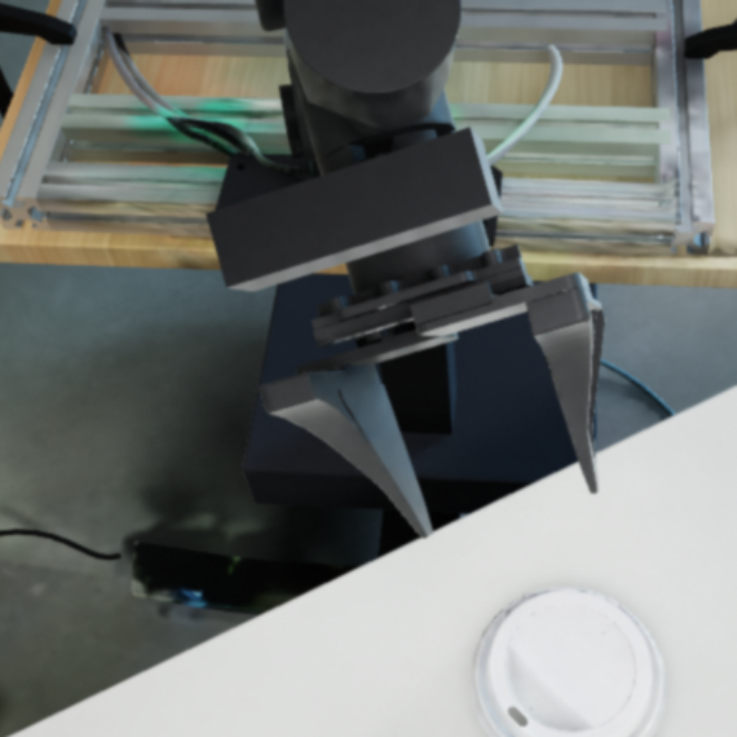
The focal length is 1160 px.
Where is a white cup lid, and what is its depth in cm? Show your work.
Pixel: (605, 689)
Opposite edges: (472, 663), (662, 663)
Size in the image = 662 − 472 = 190 px
Actual size ≈ 9.0 cm
Depth = focal length × actual size / size in the image = 1160 × 9.0 / 190 = 54.9 cm
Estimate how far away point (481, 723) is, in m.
0.54
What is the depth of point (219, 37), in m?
0.98
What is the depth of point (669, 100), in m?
0.89
